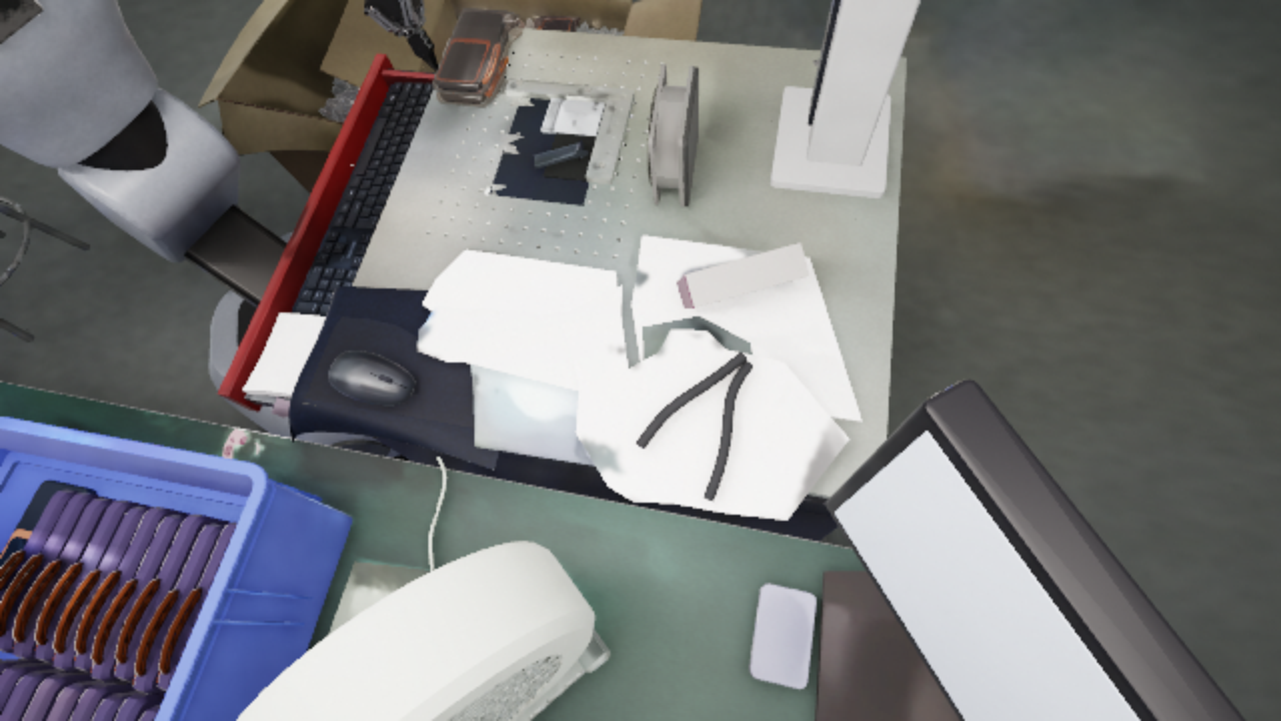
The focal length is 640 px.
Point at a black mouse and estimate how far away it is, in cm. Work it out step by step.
Pixel: (377, 387)
Opposite edges: (334, 361), (409, 398)
Span in pixels = sqrt((409 - 334)^2 + (398 - 361)^2) = 84 px
True span ≈ 9.5 cm
Distance = focal length * true span / span in pixels = 640 * 9.5 / 84 = 72.4 cm
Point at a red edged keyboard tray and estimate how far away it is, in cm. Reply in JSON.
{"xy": [277, 291], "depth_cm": 87.3}
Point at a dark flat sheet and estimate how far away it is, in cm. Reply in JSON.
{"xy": [609, 117], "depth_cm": 87.1}
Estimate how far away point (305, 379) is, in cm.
75.9
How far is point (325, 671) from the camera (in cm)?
39.8
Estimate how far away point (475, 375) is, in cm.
73.9
